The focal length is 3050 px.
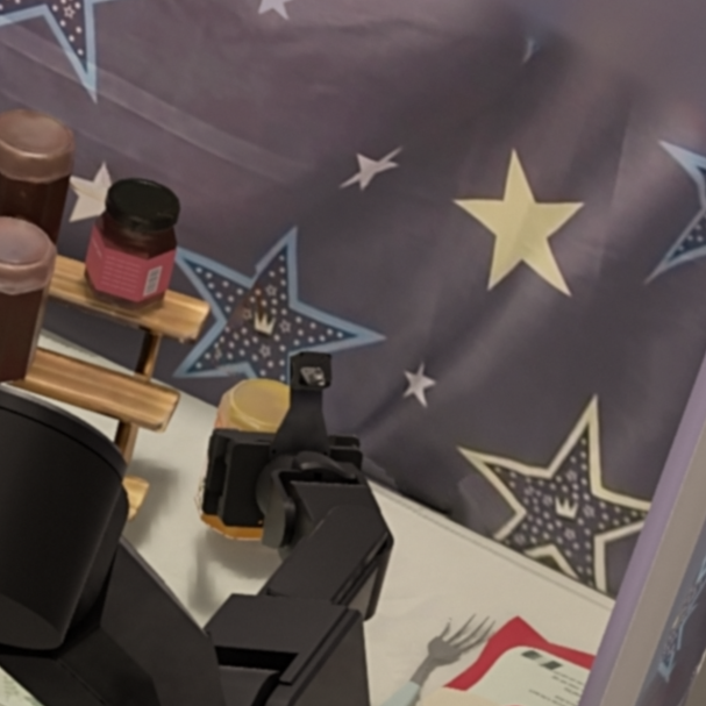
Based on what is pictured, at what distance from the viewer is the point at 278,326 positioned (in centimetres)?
248.1

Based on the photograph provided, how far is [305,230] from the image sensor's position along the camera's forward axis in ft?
7.971

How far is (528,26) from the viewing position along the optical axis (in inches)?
88.96

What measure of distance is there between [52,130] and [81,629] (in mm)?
736

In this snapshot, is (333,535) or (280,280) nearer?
(333,535)

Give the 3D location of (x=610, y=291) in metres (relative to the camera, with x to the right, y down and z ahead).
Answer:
(0.194, -0.047, 2.313)

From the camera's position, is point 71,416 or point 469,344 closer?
point 71,416

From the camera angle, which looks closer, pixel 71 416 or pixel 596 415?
pixel 71 416

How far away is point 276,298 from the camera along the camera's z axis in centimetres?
247.3

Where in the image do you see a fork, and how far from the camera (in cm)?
(396, 704), 224.6 cm

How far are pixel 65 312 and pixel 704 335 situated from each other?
55.2cm

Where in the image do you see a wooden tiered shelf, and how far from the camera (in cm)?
[72,379], 232.4 cm

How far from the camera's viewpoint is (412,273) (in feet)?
7.873

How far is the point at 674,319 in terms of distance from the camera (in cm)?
230.1

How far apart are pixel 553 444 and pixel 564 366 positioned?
0.246ft

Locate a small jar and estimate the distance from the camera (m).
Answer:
(133, 257), 2.298 m

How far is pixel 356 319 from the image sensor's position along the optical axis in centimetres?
244.9

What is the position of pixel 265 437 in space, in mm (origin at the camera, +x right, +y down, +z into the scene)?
(-65, 63, 2261)

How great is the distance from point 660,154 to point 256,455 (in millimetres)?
369

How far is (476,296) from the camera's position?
2.375 m
